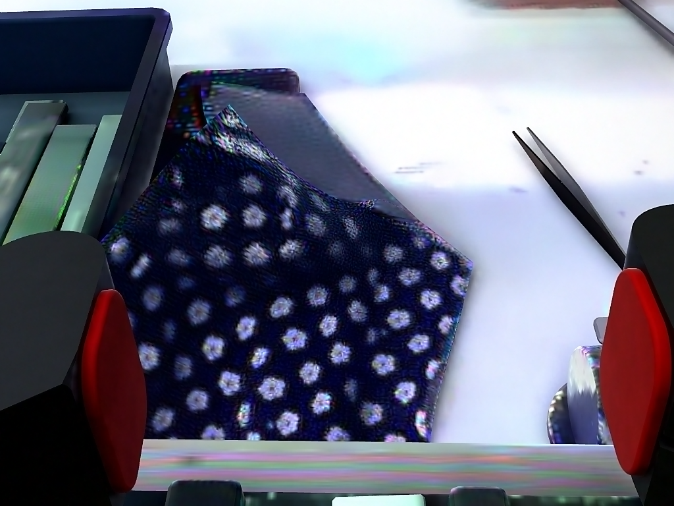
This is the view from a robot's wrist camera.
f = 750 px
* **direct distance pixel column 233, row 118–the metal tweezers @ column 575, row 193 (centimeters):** 18
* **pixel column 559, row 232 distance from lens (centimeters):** 38
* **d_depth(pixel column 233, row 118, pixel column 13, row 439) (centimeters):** 24
